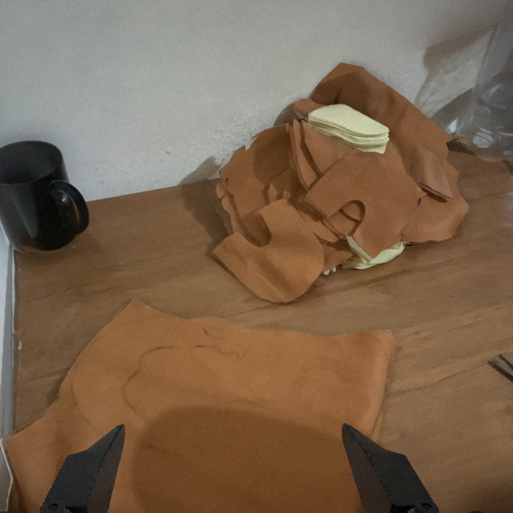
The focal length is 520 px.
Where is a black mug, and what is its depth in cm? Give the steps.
Location: (36, 204)
Edge pixels: (15, 142), (58, 250)
Span in pixels = sqrt((58 - 15)^2 + (250 - 142)^2) = 116 px
Physical span ≈ 12.9 cm
Depth = focal length * physical span / span in pixels = 520 * 12.9 / 116 = 57.8 cm
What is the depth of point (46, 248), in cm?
58.9
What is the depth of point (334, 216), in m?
0.568
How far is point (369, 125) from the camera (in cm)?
61.7
